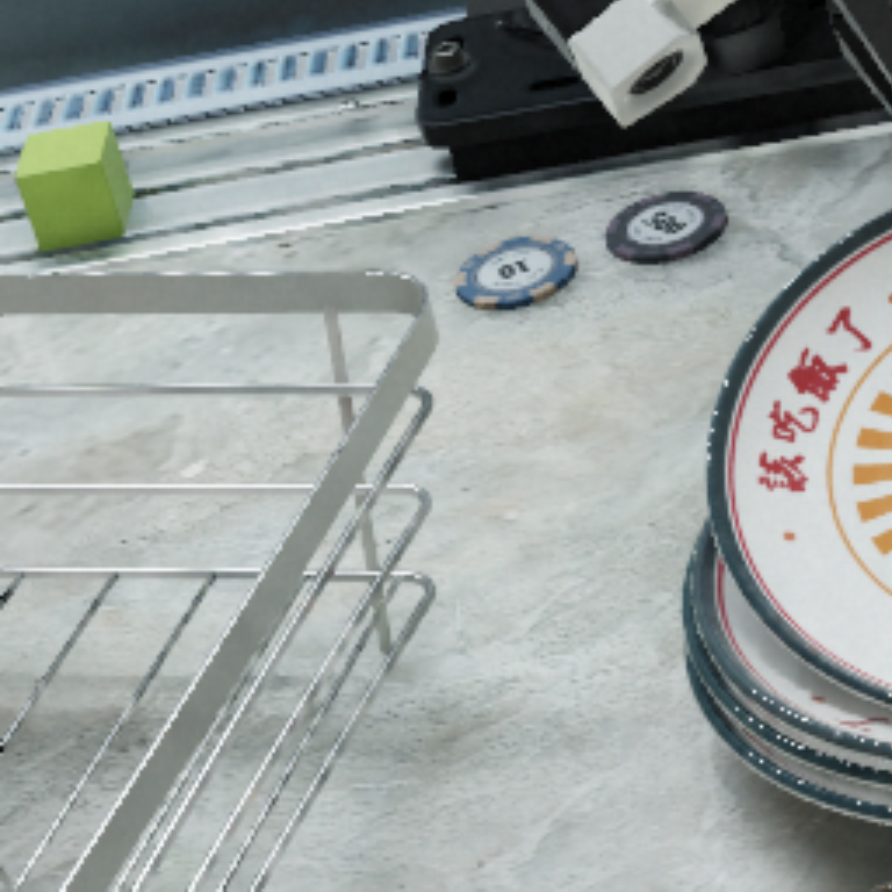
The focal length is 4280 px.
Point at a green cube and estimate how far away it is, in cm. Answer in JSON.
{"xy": [74, 193], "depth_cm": 140.9}
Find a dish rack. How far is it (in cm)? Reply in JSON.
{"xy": [283, 576], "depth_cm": 104.1}
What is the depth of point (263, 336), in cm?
135.5
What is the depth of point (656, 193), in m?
1.384
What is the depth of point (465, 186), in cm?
140.6
